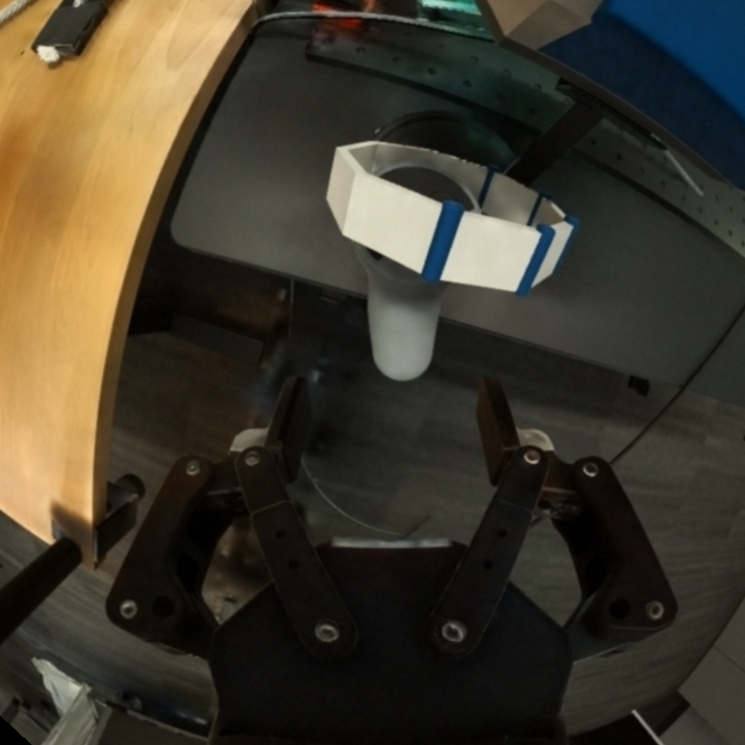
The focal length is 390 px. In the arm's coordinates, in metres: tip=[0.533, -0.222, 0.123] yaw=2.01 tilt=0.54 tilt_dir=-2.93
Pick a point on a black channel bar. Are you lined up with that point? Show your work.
Black channel bar: at (75, 31)
Going straight down, the gripper lands at: (386, 369)
Error right in the image ≈ -0.272 m
Error up in the image ≈ 0.274 m
Image right, in the arm's axes = (cos(yaw), sin(yaw)) = (cos(2.01), sin(2.01)) = (-0.425, 0.905)
Image up, in the arm's axes = (-sin(yaw), cos(yaw)) = (-0.905, -0.425)
Move = error right · image right + error up · image up = -0.272 · (-0.425, 0.905) + 0.274 · (-0.905, -0.425) = (-0.132, -0.363) m
New position = tip + move = (0.533, -0.222) + (-0.132, -0.363) = (0.401, -0.585) m
Length of the move = √((-0.132)² + (-0.363)²) = 0.386 m
Lined up (within 0.02 m)? 0.386 ≥ 0.02, so no
